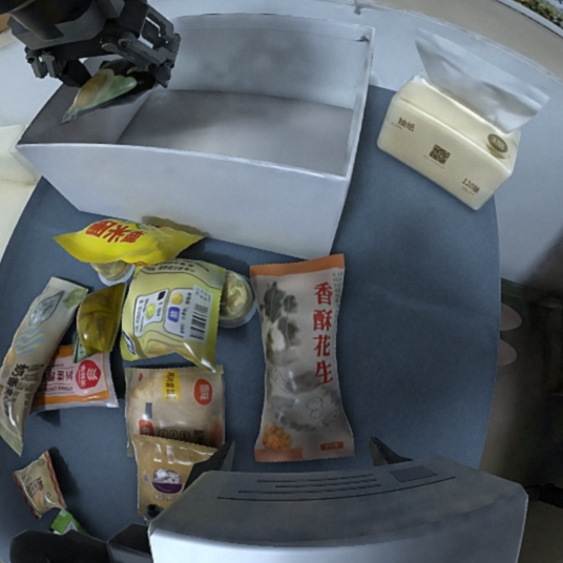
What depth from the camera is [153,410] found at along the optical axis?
8.37 inches

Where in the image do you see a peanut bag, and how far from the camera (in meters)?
(289,415), 0.197 meters

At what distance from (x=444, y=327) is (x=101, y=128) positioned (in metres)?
0.43

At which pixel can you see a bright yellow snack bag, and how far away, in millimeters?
(99,241), 192 millimeters

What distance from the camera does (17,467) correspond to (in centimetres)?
20.3

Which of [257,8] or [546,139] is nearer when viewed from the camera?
[257,8]

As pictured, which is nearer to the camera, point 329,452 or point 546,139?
point 329,452

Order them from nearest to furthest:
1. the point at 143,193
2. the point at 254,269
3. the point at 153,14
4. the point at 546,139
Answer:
the point at 153,14
the point at 143,193
the point at 254,269
the point at 546,139

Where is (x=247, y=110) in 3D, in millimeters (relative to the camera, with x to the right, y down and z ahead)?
(-42, -206, 324)

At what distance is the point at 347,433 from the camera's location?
0.20 metres

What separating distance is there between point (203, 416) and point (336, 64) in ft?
1.19

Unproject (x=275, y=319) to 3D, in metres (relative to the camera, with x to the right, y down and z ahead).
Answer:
(-0.004, 0.028, 0.218)

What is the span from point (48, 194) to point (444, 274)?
1.569 ft

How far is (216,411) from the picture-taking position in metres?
0.22

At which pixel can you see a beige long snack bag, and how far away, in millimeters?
(27, 343), 206 millimeters

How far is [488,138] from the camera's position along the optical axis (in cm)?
21.7

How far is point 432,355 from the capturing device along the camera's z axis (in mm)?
237

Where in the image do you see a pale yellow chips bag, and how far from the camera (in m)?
(169, 295), 0.203 m

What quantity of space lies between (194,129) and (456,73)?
0.29 metres

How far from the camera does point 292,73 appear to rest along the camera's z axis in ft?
0.95

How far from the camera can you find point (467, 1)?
270 millimetres

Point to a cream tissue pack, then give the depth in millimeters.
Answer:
(476, 113), 227 millimeters
